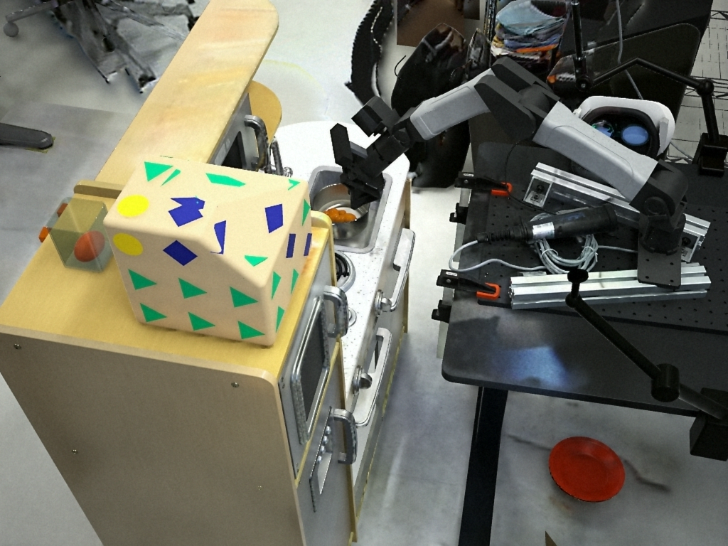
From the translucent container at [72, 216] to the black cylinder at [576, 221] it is 0.9 metres.
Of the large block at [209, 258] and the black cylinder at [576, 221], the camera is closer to the large block.
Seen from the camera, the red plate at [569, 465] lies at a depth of 2.0 metres.
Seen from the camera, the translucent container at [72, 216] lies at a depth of 1.1 metres.
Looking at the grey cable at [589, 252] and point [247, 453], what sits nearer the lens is point [247, 453].
